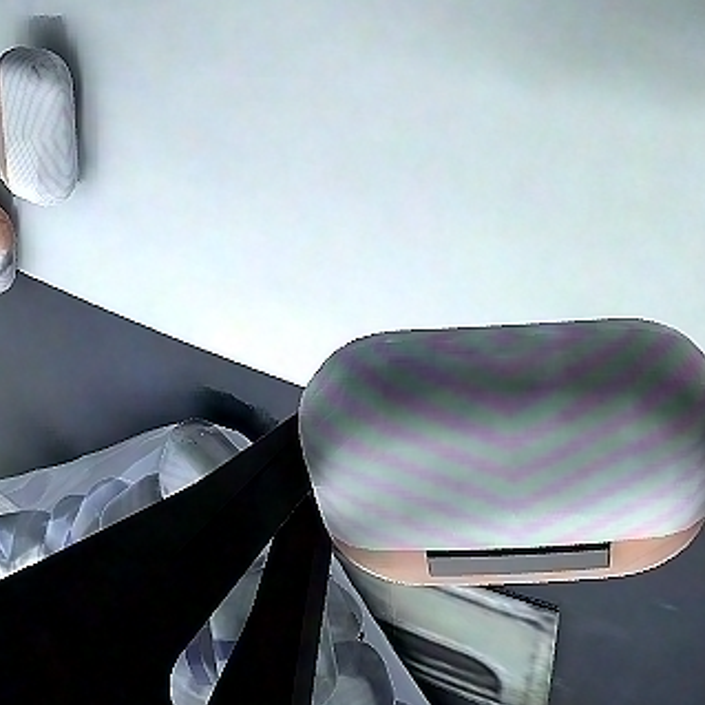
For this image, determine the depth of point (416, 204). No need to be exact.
20 cm
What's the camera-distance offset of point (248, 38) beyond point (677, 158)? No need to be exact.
5 cm
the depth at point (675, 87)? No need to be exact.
14 cm
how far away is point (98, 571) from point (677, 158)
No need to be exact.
15 cm
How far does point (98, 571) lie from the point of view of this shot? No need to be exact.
7 cm
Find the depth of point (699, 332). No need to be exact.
17 cm
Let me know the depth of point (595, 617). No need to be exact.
23 cm
